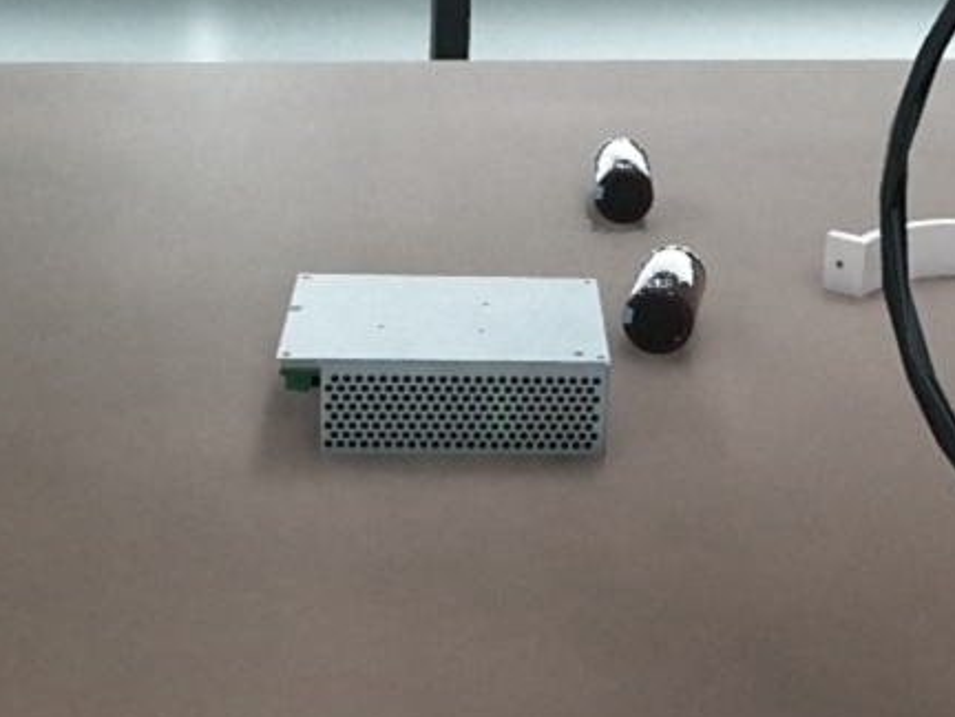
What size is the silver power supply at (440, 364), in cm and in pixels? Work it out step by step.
Real size ~ 12.7 cm
Endpoints: (281, 363), (610, 366)
Size in the image = sqrt((610 - 281)**2 + (366 - 363)**2) = 329 px
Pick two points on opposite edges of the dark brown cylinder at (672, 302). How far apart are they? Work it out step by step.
Real size ~ 3.1 cm
Endpoints: (632, 289), (698, 311)
Size in the image = sqrt((698 - 632)**2 + (311 - 289)**2) = 70 px
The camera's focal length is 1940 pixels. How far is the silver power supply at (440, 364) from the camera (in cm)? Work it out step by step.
Distance from the camera = focal length * real size / size in the image = 1940 * 12.7 / 329 = 74.9 cm
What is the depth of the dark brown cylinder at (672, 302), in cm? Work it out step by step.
Distance from the camera = focal length * real size / size in the image = 1940 * 3.1 / 70 = 85.9 cm
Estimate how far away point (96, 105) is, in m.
1.234
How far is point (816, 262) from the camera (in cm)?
102.0
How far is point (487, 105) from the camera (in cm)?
129.3
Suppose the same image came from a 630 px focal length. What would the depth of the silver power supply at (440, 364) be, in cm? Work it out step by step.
Distance from the camera = focal length * real size / size in the image = 630 * 12.7 / 329 = 24.3 cm
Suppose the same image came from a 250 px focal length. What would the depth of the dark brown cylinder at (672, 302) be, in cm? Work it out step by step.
Distance from the camera = focal length * real size / size in the image = 250 * 3.1 / 70 = 11.1 cm
